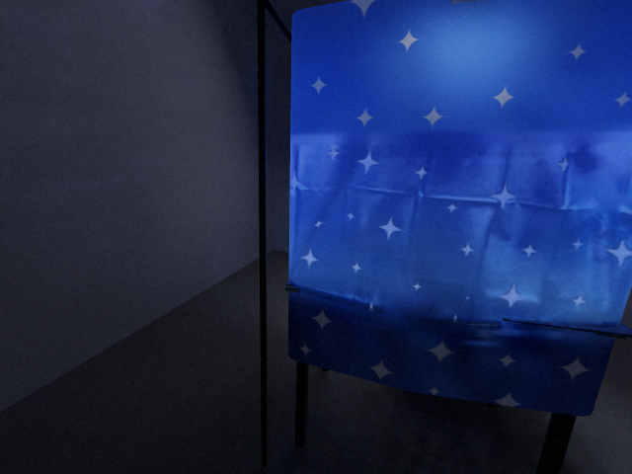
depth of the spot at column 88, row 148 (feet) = 5
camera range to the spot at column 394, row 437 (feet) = 4
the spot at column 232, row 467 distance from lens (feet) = 3
